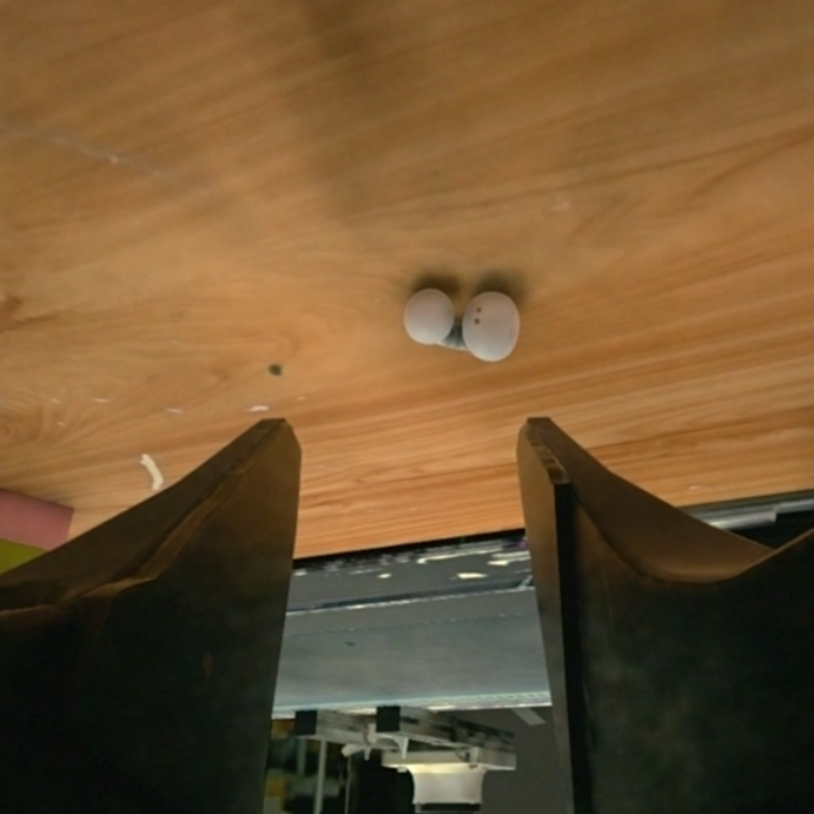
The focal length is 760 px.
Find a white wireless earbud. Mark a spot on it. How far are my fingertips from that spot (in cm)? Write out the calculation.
Where the fingertips would meet: at (401, 405), depth ~ 14.3 cm
White wireless earbud: at (424, 325), depth ~ 17.5 cm
Forward = object depth - fingertip depth = 17.5 - 14.3 = 3.2 cm
Right of the fingertips ~ 0.3 cm
Down from the fingertips ~ -1.8 cm
Total distance = sqrt(forward**2 + right**2 + down**2) = sqrt(3.2**2 + 0.3**2 + (-1.8)**2) = 3.7 cm
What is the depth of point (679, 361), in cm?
21.0
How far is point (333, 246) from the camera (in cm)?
16.8
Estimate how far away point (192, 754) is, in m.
0.090
